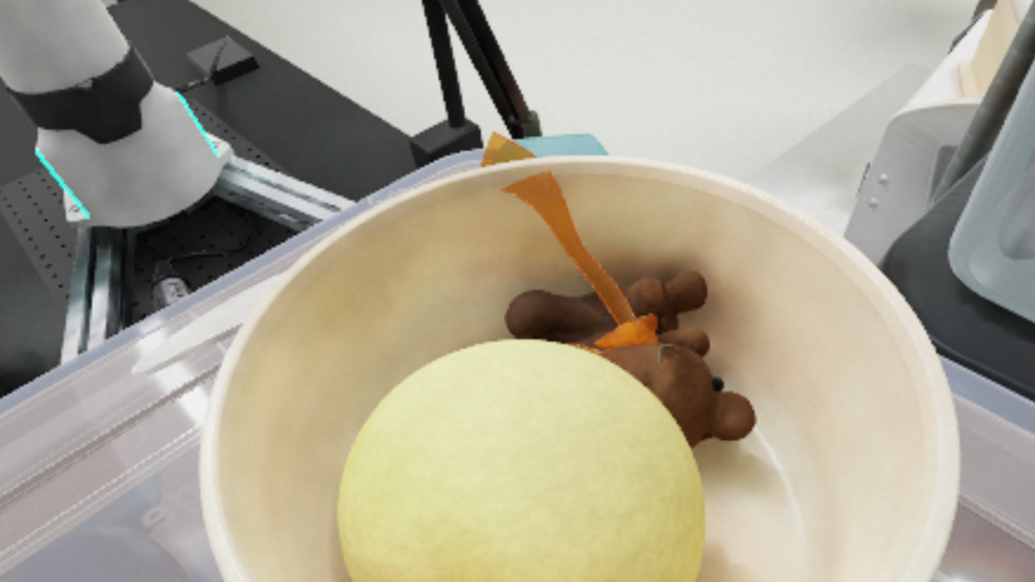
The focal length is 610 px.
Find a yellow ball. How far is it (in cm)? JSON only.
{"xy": [475, 557], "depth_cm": 8.5}
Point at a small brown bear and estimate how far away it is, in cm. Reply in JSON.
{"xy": [595, 326], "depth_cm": 15.3}
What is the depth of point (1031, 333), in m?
0.23
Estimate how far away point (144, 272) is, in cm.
69.4
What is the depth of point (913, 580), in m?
0.08
